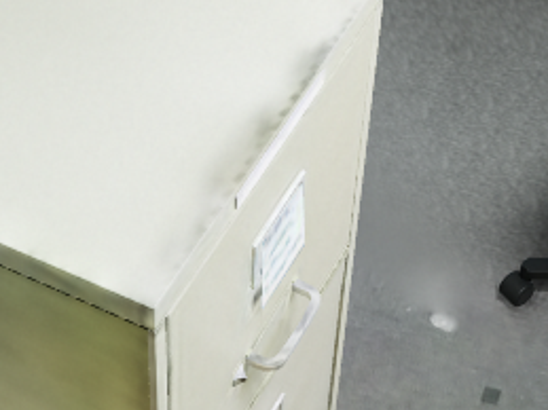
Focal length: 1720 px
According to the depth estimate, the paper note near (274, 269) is 1.36 metres from the camera.
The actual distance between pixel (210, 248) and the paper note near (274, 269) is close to 0.16 metres.
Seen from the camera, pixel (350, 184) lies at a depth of 1.53 metres.
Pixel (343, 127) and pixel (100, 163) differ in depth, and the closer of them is pixel (100, 163).
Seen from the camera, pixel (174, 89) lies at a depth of 1.28 metres.
